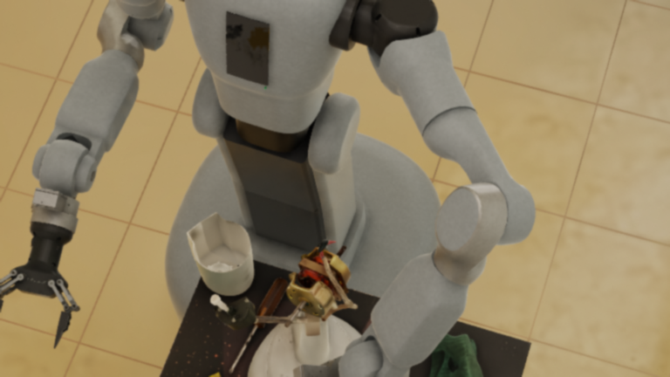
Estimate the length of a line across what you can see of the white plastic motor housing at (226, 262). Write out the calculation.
True size ≈ 15.0 cm
Edge pixels: (208, 216), (240, 294)
Apparent size = √((240 - 208)² + (294 - 216)²) = 84 px
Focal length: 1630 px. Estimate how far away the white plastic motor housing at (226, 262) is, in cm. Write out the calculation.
Distance = focal length × true size / apparent size = 1630 × 15.0 / 84 = 291.1 cm
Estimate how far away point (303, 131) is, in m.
2.803
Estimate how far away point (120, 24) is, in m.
2.824
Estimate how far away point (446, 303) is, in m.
2.350
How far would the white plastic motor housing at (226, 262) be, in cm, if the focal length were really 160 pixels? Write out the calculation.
Distance = focal length × true size / apparent size = 160 × 15.0 / 84 = 28.6 cm
